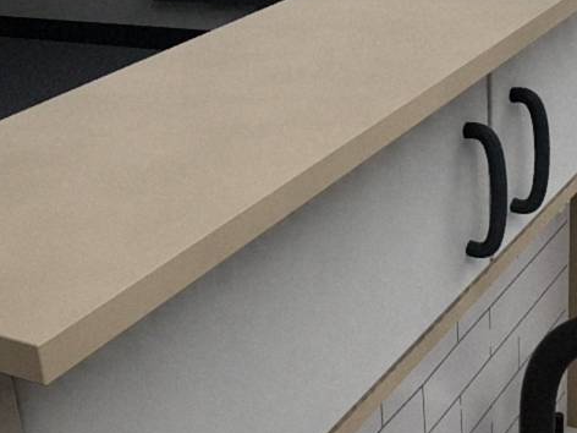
The spot at pixel (523, 75) appears at a camera distance of 530 mm.
From the viewpoint of this photo, the spot at pixel (430, 136) is 450 mm away.
The z-distance from the camera to the spot at pixel (427, 416) is 652 mm.
